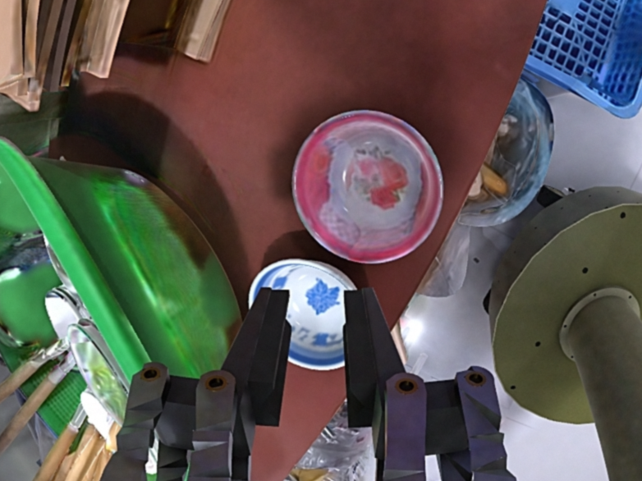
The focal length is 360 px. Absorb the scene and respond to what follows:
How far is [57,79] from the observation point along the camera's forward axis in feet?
0.475

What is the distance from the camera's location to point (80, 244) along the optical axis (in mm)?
144

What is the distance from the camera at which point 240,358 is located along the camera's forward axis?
10.8 cm

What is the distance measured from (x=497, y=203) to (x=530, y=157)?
100mm

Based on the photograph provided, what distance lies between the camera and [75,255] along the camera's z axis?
0.140 m

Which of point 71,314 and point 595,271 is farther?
point 595,271

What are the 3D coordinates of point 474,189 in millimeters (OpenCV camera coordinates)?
(236, -75, 519)

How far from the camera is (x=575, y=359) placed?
55.2 centimetres

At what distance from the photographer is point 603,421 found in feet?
1.240

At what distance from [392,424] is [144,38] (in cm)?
26.9

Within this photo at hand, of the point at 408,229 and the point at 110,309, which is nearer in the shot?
the point at 110,309

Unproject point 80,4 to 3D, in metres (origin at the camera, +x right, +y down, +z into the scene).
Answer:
(-0.128, -0.118, 0.131)

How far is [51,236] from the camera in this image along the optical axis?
0.137m

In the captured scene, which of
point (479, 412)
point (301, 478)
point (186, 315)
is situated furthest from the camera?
point (301, 478)

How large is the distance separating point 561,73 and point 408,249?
1.510 feet

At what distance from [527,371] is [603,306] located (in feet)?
0.764

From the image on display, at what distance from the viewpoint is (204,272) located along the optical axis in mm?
244

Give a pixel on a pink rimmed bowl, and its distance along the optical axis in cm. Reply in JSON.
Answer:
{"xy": [382, 214], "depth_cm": 22.6}
